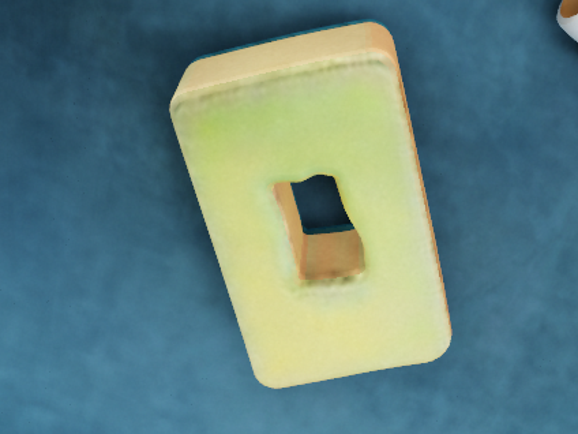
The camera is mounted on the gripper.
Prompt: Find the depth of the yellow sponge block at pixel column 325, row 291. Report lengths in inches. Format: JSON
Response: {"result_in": 10.2}

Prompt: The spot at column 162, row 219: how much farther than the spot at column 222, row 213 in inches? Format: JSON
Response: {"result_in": 1.5}

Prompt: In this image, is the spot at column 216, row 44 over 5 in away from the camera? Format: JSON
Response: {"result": true}

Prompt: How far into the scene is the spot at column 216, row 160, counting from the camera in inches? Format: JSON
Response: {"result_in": 9.5}

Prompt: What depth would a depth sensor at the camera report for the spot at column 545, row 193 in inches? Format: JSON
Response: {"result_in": 10.8}

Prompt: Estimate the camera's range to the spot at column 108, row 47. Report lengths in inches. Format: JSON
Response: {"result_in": 10.3}

